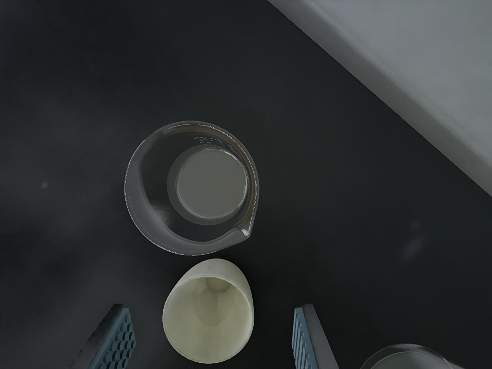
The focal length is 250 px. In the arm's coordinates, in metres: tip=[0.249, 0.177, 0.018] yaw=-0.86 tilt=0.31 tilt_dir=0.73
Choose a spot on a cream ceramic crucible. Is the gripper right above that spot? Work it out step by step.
Cream ceramic crucible: pixel (214, 299)
Going straight down, the gripper lands at: (223, 279)
Error right in the image ~ -0.005 m
Error up in the image ~ -0.012 m
Image right, in the arm's axes = (cos(yaw), sin(yaw)) = (cos(-0.86), sin(-0.86)) = (0.652, -0.758)
Image up, in the arm's axes = (-sin(yaw), cos(yaw)) = (0.758, 0.652)
Move = error right * image right + error up * image up = -0.005 * (0.652, -0.758) + (-0.012) * (0.758, 0.652) = (-0.012, -0.004) m
New position = tip + move = (0.249, 0.177) + (-0.012, -0.004) = (0.237, 0.173) m
Length of the move = sqrt((-0.012)**2 + (-0.004)**2) = 0.013 m
Lined up (within 0.02 m)? 0.013 < 0.02, so yes
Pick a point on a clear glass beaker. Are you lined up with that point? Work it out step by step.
Clear glass beaker: pixel (198, 200)
Going straight down, the gripper lands at: (223, 279)
Error right in the image ~ -0.011 m
Error up in the image ~ 0.052 m
Image right, in the arm's axes = (cos(yaw), sin(yaw)) = (cos(-0.86), sin(-0.86)) = (0.652, -0.758)
Image up, in the arm's axes = (-sin(yaw), cos(yaw)) = (0.758, 0.652)
Move = error right * image right + error up * image up = -0.011 * (0.652, -0.758) + 0.052 * (0.758, 0.652) = (0.032, 0.042) m
New position = tip + move = (0.249, 0.177) + (0.032, 0.042) = (0.281, 0.219) m
Length of the move = sqrt(0.032**2 + 0.042**2) = 0.053 m
Lined up (within 0.02 m)? 0.053 >= 0.02, so no
